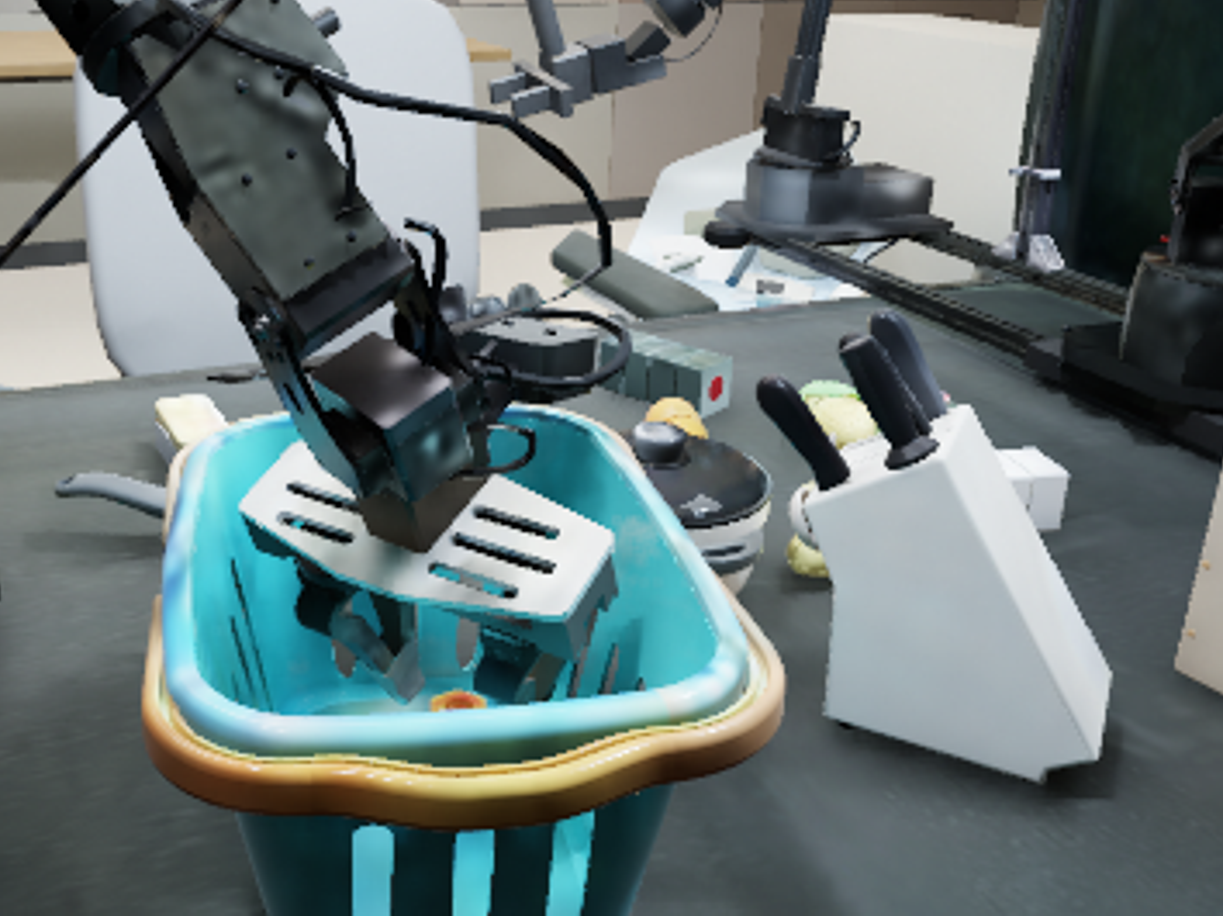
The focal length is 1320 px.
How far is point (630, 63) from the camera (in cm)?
124.5
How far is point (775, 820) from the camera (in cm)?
52.4
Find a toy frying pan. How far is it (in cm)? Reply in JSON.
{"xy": [88, 489], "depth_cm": 71.9}
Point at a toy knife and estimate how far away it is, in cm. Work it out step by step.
Location: (792, 416)
Endpoints: (763, 377), (841, 487)
Apparent size = sqrt((841 - 763)^2 + (487 - 377)^2) = 135 px
True size ≈ 5.6 cm
Depth = focal length * true size / apparent size = 1320 * 5.6 / 135 = 54.8 cm
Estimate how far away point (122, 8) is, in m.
0.408
